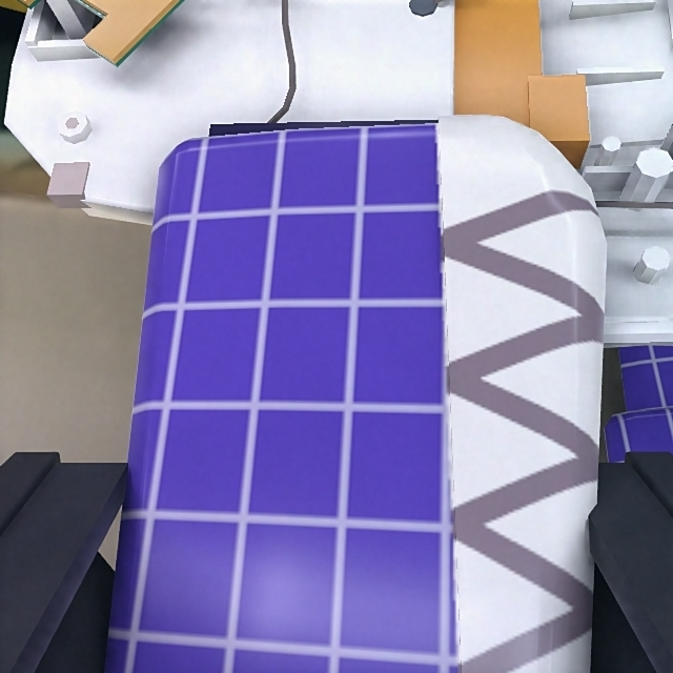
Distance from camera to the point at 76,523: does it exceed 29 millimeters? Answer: Yes.
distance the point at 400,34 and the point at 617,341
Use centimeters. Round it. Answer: Roughly 5 centimeters.
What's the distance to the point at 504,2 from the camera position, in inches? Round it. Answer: Roughly 4 inches.
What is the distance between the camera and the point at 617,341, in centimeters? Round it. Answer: Roughly 8 centimeters.
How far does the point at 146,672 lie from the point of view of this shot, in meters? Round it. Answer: Roughly 0.07 meters.
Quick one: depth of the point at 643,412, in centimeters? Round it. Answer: Roughly 15 centimeters.
